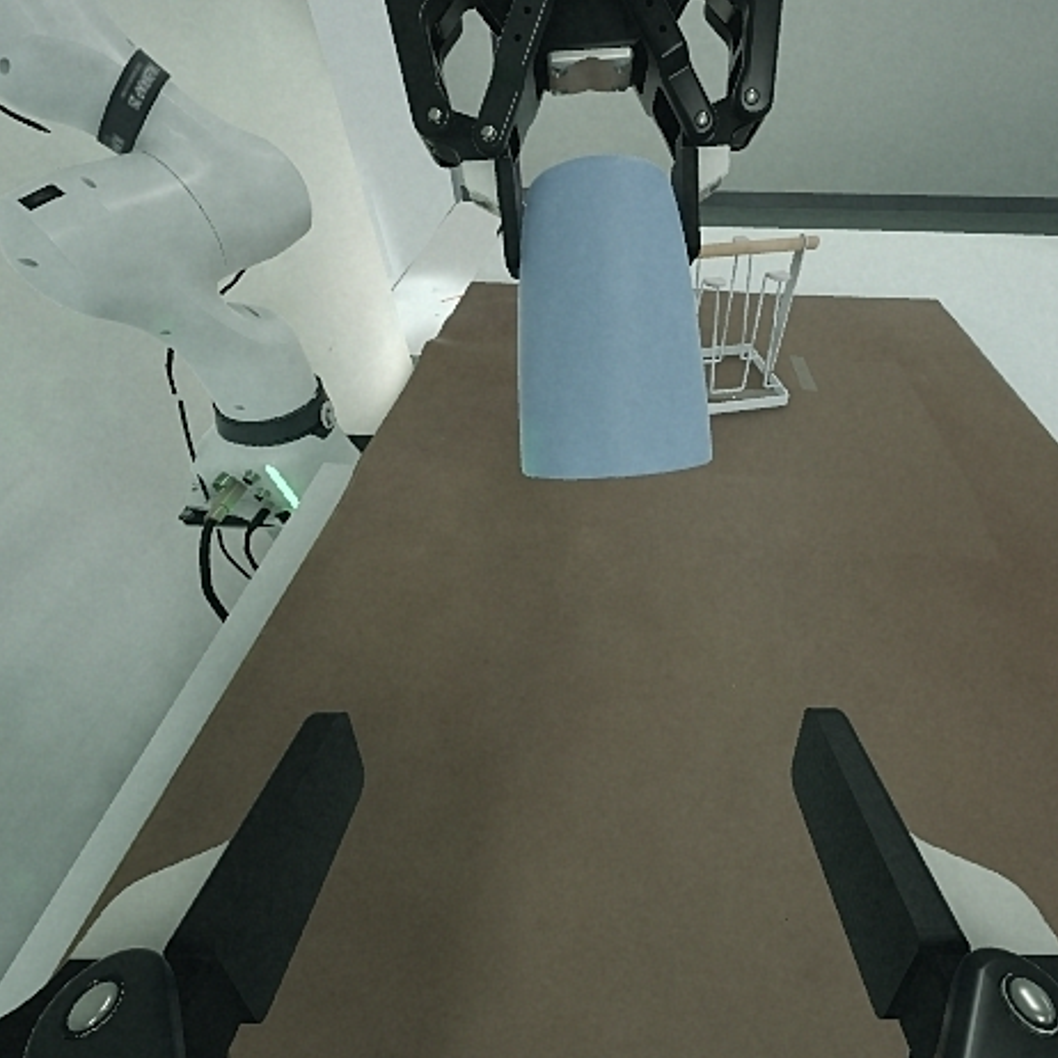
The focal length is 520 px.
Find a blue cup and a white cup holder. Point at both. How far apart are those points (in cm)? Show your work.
Blue cup: pixel (621, 326), depth ~ 17.5 cm
White cup holder: pixel (743, 243), depth ~ 56.6 cm
Gap in the image plane ~ 26.8 cm
Depth gap = 56.6 - 17.5 = 39.1 cm
Straight-line distance = sqrt(gap in the image plane**2 + depth gap**2) = sqrt(26.8**2 + 39.1**2) = 47.4 cm
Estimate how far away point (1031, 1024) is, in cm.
5.5
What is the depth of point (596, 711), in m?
0.405
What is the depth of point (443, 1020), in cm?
28.9
